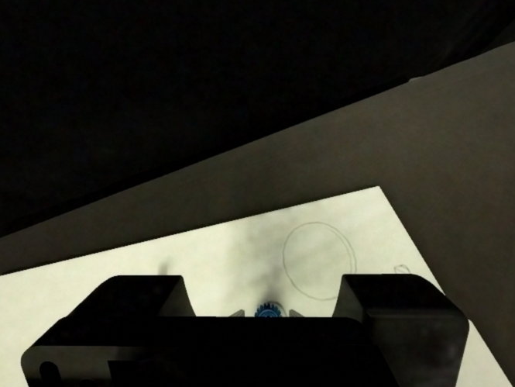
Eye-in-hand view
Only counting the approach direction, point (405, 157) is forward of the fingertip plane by 122 mm.
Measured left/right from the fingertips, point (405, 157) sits 168 mm to the right.
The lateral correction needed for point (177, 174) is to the left.
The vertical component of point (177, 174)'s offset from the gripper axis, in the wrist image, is 73 mm up.
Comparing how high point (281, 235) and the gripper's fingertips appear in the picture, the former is higher.
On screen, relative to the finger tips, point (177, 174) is higher.
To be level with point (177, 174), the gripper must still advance 110 mm.
